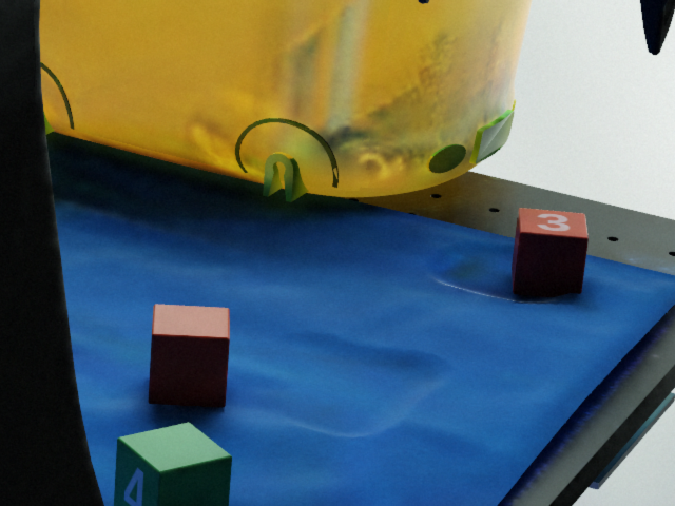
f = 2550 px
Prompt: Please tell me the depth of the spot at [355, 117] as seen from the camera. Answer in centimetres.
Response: 116.1 cm

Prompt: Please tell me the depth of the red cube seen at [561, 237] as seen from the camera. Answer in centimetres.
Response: 109.8 cm

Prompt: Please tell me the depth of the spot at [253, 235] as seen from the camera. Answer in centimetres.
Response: 115.0 cm

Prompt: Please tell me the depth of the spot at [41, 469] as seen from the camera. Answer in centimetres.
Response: 50.8 cm

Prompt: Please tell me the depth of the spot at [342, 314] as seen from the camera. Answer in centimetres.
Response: 106.7 cm

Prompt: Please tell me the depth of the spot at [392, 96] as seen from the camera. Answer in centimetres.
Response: 116.2 cm

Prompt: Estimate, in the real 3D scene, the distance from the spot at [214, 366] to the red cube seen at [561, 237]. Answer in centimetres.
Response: 19.5 cm

